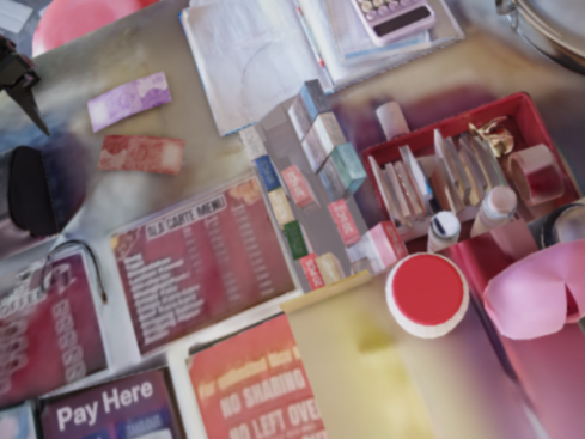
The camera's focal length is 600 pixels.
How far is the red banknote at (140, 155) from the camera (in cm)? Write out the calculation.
Physical span ~ 6.5 cm
Opposite edges: (140, 170), (142, 135)
Span in pixels = sqrt((142 - 140)**2 + (170 - 135)**2) = 35 px
Depth = focal length * physical span / span in pixels = 600 * 6.5 / 35 = 111.4 cm
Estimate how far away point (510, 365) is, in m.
0.620
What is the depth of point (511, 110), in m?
0.934
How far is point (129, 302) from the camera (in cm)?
97.5
